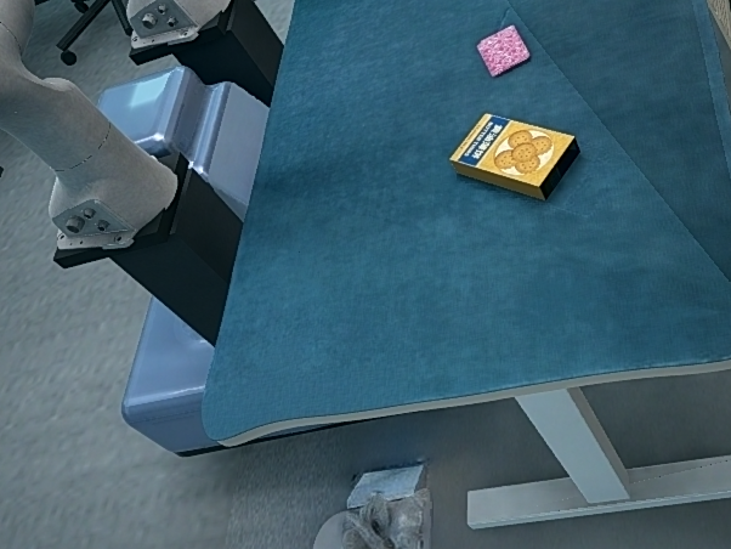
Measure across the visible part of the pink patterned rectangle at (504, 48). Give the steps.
Physical size ~ 5.7 cm
Edge pixels: (487, 57), (521, 40)
Size in the image = sqrt((521 - 487)**2 + (57 - 40)**2) = 38 px
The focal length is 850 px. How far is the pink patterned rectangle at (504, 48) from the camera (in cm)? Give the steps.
Depth = focal length * physical size / size in the image = 850 * 5.7 / 38 = 127.5 cm
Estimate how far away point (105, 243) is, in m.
1.329
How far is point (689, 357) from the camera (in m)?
0.882
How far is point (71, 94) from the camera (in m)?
1.194
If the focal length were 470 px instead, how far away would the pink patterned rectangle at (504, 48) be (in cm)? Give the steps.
Depth = focal length * physical size / size in the image = 470 * 5.7 / 38 = 70.5 cm
